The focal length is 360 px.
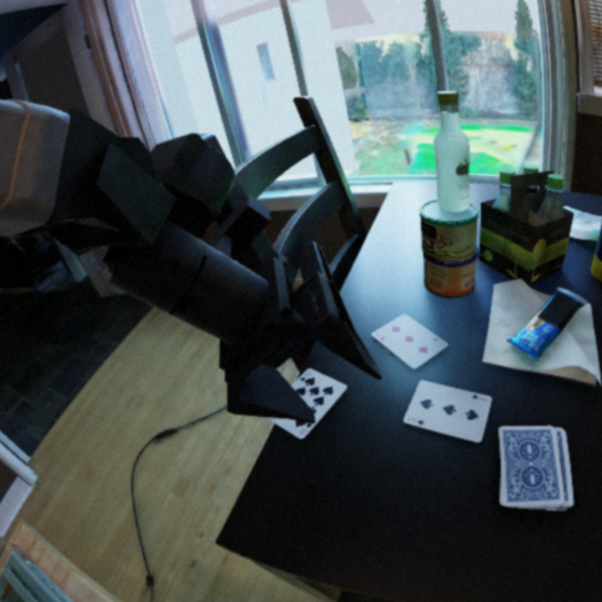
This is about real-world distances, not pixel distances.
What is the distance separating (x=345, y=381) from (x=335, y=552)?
0.677ft

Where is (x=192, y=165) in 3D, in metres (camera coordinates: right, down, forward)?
(-0.078, -0.098, 0.238)

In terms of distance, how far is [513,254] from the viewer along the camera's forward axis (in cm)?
47.8

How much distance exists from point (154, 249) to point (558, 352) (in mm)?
438

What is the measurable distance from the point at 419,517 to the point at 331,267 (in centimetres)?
49.2

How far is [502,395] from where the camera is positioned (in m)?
0.347

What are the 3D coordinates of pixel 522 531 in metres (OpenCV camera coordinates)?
(0.195, 0.202, 0.224)

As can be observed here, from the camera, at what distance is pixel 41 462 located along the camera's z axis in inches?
50.98

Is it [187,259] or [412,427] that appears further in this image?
[412,427]

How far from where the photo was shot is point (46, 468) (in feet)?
4.136

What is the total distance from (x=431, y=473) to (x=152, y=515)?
1.147 metres

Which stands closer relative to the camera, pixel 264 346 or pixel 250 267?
pixel 264 346

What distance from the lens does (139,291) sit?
0.706 ft

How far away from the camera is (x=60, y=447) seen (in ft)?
4.459

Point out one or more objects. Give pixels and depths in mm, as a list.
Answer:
- cable (170,430): 1320 mm
- frosted bottle (450,181): 424 mm
- tin (451,277): 480 mm

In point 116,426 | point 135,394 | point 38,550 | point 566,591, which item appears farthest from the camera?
point 135,394

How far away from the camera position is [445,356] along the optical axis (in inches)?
16.34

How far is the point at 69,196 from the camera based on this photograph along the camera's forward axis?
5.36 inches
